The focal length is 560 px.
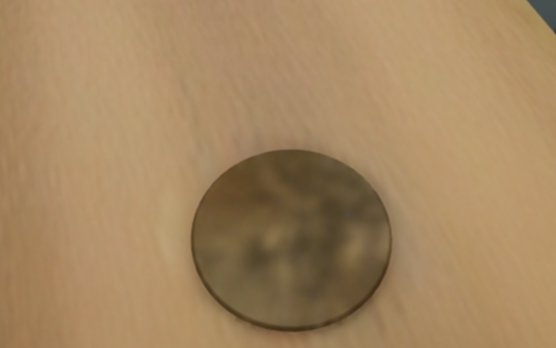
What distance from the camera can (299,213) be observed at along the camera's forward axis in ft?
0.470

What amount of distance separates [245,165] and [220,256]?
27mm

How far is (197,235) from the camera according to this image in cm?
14.1

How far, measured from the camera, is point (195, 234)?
141mm

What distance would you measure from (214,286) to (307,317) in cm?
2.3

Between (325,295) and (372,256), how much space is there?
0.015 meters

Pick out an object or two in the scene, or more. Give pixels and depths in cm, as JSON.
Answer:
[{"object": "brown disc", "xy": [319, 222], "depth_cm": 14.2}]

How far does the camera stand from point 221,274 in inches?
5.32

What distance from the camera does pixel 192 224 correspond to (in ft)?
0.471

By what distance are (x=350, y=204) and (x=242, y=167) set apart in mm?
31

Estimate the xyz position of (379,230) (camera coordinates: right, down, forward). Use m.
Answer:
(0.025, 0.014, 0.141)

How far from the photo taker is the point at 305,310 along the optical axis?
13.0 cm

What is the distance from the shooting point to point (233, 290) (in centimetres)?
13.3

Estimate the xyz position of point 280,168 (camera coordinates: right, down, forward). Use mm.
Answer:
(1, -2, 151)

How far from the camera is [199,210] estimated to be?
14.5cm
